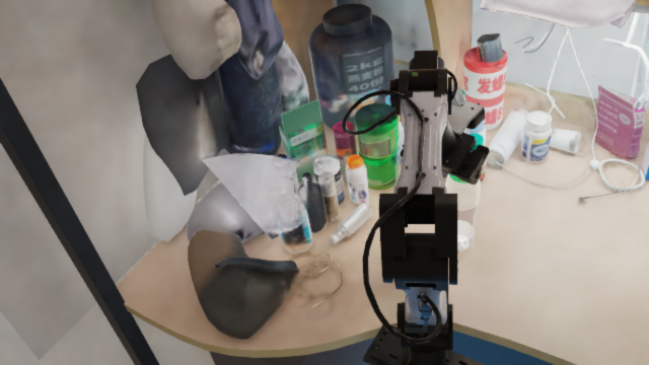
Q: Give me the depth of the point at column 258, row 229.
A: ~1.34 m.
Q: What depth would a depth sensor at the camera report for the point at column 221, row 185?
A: ~1.37 m.
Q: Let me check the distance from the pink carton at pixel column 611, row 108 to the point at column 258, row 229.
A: ~0.80 m.
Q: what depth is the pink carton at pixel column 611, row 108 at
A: ~1.34 m.
